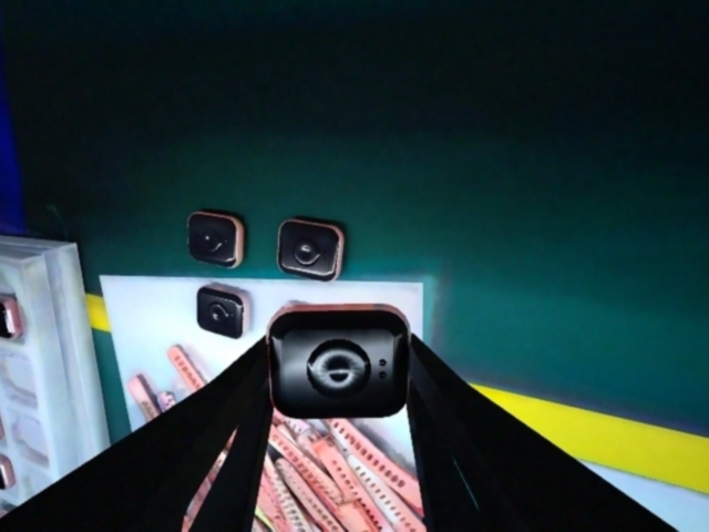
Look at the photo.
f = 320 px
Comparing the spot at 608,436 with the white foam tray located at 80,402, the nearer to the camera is the spot at 608,436.
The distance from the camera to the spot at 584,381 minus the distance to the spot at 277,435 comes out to -6 centimeters.
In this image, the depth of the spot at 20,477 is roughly 32 centimeters.
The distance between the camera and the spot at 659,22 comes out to 14 centimeters.
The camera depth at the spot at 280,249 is 21 centimeters.
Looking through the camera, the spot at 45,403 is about 28 centimeters away.
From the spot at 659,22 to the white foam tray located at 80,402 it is 48 centimeters.
